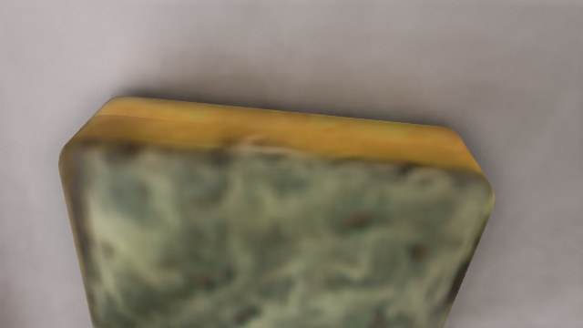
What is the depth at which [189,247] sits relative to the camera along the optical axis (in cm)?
7.8

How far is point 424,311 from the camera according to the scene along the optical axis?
8.5cm

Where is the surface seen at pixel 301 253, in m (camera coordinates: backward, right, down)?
(-0.078, 0.002, 0.016)

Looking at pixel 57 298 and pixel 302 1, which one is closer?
pixel 302 1

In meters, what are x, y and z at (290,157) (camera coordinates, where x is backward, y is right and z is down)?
(-0.070, 0.000, -0.001)

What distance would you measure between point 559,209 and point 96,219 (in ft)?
0.31

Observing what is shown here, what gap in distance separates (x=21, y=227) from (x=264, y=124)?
66 mm

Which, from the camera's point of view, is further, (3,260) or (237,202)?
(3,260)

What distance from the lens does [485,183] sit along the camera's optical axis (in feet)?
0.23

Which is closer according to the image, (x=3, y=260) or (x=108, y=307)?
(x=108, y=307)

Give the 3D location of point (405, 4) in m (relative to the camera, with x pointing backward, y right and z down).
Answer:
(-0.074, 0.019, -0.027)

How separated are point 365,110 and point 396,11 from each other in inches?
0.74

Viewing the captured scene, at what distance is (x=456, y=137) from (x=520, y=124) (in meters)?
0.01

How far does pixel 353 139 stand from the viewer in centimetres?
7.7

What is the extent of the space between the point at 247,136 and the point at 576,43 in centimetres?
6.0

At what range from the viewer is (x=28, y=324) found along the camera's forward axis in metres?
0.12

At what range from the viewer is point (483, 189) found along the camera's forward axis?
7.0 cm

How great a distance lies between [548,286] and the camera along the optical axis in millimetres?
108

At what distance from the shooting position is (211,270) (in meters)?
0.08

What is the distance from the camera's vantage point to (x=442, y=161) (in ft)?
0.24
